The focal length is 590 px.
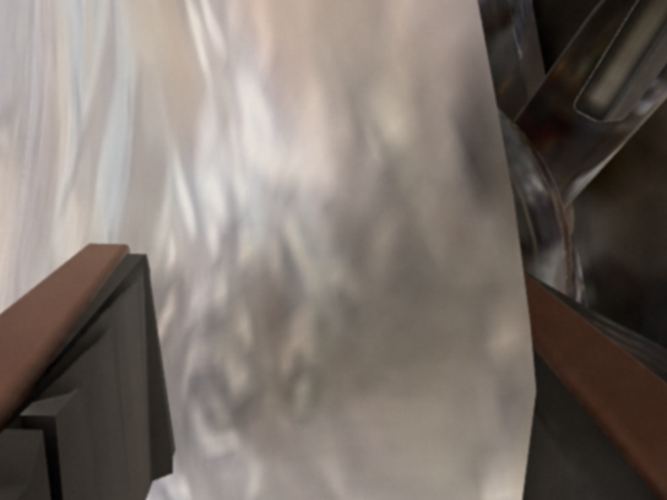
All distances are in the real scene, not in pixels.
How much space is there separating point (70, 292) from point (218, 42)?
2.3cm

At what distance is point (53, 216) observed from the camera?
108mm

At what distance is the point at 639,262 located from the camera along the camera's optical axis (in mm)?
247

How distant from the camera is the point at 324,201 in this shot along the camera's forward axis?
0.04 m

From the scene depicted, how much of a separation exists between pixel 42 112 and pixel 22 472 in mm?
116

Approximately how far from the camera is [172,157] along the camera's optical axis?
6.4cm

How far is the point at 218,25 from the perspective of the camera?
4.6 cm

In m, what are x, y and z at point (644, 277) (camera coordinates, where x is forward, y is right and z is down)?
(0.247, 0.119, 0.012)

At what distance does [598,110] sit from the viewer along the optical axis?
103 millimetres

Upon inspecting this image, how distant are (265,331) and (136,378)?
0.01 meters

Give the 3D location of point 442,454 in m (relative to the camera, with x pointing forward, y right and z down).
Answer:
(0.038, 0.007, 0.013)

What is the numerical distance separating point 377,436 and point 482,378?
1.3cm

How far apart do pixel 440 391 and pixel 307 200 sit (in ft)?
0.05

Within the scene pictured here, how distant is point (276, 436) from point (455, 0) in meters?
0.04

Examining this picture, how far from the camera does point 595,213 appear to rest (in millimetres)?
255

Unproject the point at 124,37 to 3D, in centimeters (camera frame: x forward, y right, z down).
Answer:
(7.0, -2.5, -2.5)

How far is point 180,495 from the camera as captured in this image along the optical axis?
0.07 meters

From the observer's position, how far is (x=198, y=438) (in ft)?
0.22
